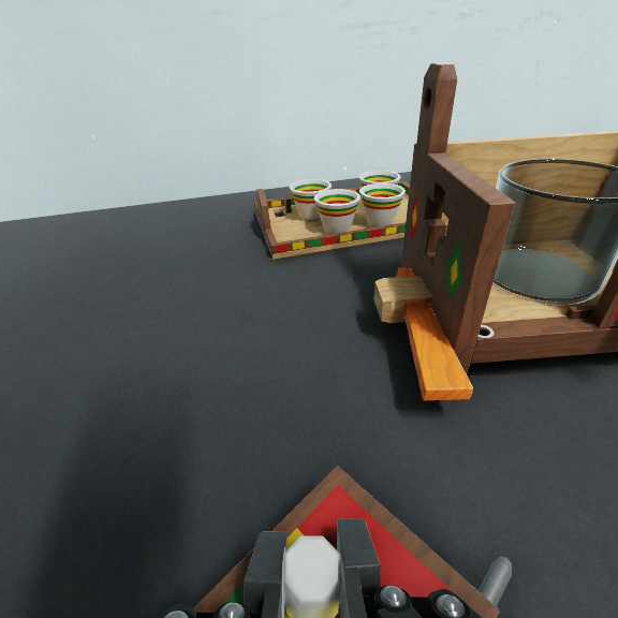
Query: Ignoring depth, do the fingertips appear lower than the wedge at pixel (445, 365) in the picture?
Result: Yes
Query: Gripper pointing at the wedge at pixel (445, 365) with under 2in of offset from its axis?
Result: No
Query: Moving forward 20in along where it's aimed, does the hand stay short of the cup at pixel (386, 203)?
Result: No
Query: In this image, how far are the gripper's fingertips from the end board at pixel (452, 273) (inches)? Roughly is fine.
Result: 5in
